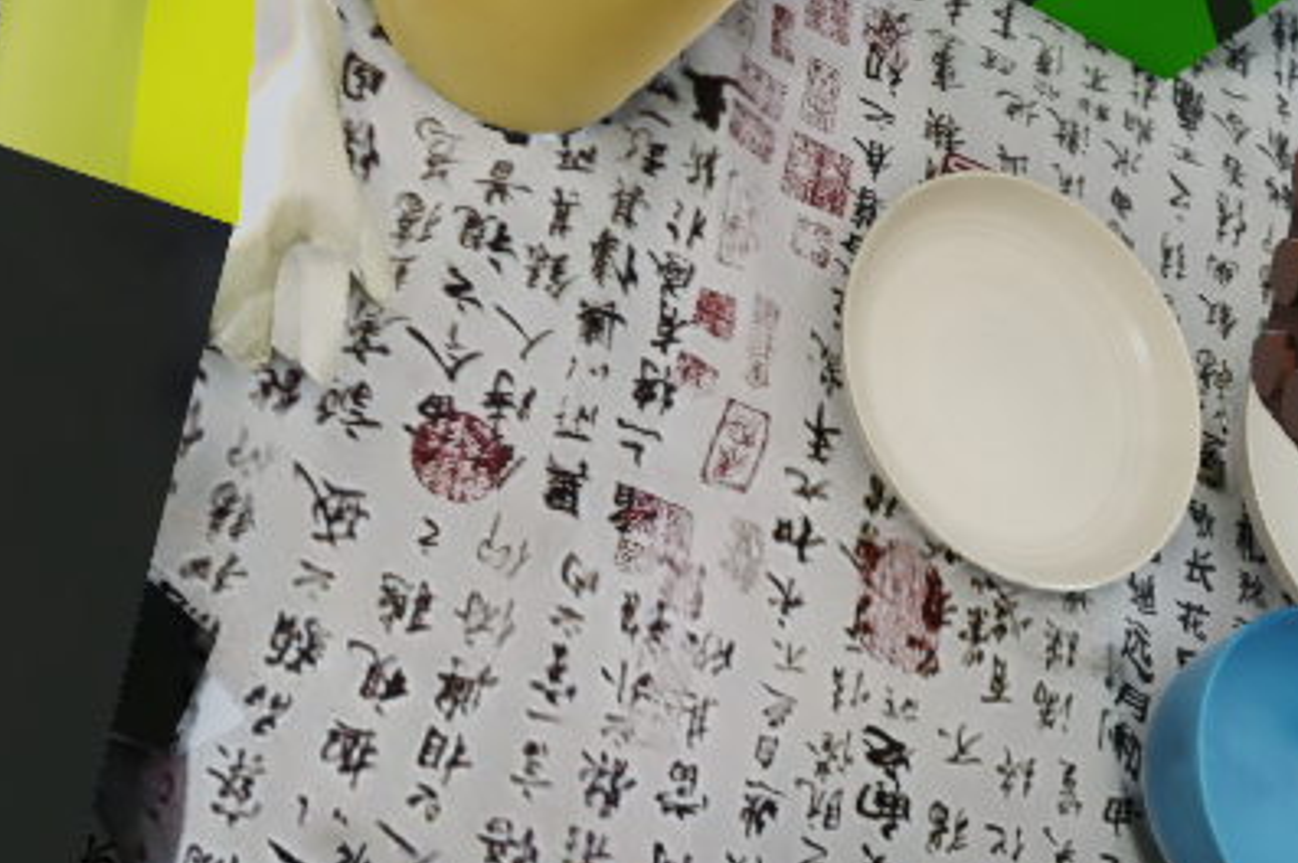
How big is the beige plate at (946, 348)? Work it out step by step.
Real size ≈ 19.6 cm
Opposite edges: (919, 183), (1118, 580)
Size in pixels = √((1118 - 919)² + (580 - 183)²) = 444 px
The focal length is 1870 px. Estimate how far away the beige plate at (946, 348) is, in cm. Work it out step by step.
Distance from the camera = focal length × real size / size in pixels = 1870 × 19.6 / 444 = 82.5 cm
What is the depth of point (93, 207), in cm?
47.9
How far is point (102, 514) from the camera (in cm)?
45.4
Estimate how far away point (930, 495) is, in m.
0.819
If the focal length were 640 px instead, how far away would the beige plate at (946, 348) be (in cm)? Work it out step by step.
Distance from the camera = focal length × real size / size in pixels = 640 × 19.6 / 444 = 28.3 cm
